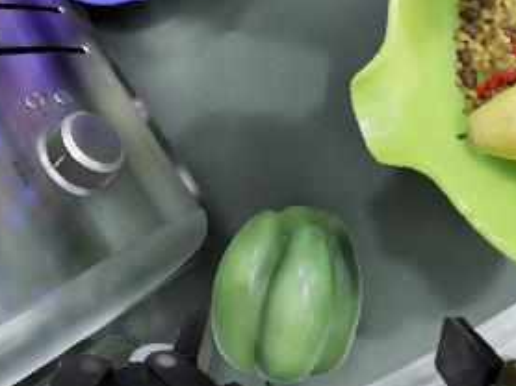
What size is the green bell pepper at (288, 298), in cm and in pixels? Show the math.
True size ~ 8.6 cm
Opposite edges: (243, 226), (333, 370)
Size in pixels = sqrt((333 - 243)**2 + (370 - 226)**2) = 170 px
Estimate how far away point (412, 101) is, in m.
0.176
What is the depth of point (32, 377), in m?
0.396
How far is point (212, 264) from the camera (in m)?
0.294
